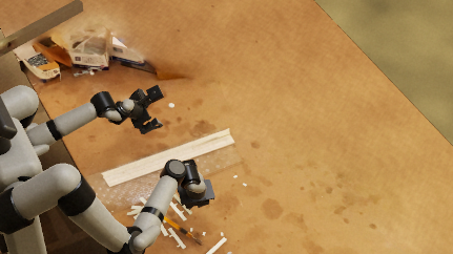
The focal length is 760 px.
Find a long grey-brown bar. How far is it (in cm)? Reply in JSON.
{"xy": [8, 46], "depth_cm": 276.1}
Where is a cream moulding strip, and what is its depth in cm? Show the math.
Position in the image: (223, 141)
Edges: (105, 180), (231, 136)
Size in the image = sqrt((231 - 105)^2 + (180 - 136)^2) = 133 px
Real size: about 45.1 cm
Depth = focal length * real size / size in the image = 760 * 45.1 / 133 = 257.7 cm
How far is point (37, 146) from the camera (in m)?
2.216
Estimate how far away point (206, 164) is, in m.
2.520
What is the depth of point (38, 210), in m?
1.727
